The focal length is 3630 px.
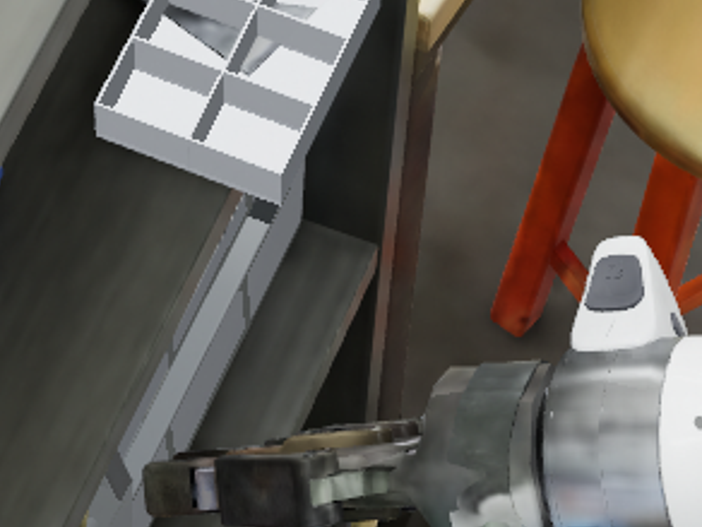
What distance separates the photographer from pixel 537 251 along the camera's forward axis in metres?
3.211

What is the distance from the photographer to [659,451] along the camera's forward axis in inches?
52.61

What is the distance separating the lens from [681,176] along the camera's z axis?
2.698 meters

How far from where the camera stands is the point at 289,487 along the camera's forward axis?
53.95 inches

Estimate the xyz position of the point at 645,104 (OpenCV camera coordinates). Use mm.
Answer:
(217, -117, 2676)

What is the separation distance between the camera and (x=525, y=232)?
320.3 centimetres

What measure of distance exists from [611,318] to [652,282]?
2.4 centimetres

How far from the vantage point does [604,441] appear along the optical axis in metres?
1.343

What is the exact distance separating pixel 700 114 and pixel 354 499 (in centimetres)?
132.5

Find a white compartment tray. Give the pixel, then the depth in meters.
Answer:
(200,126), 1.611 meters

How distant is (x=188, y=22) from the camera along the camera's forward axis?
1.659 m

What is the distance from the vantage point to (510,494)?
1365mm

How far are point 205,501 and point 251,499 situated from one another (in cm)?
3.8

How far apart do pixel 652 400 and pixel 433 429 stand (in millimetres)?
90

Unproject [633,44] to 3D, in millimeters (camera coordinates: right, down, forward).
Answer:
(210, -163, 2705)
